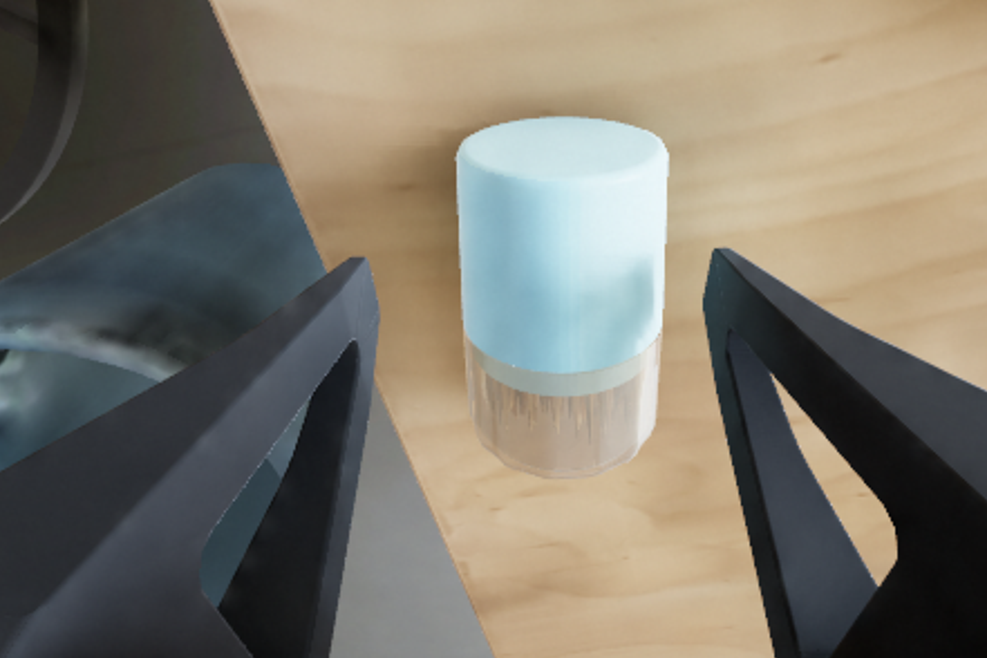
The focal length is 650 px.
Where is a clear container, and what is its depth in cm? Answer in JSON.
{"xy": [551, 186], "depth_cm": 10.7}
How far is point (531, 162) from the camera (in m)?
0.114
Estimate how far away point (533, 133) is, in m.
0.129
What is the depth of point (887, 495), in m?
0.063
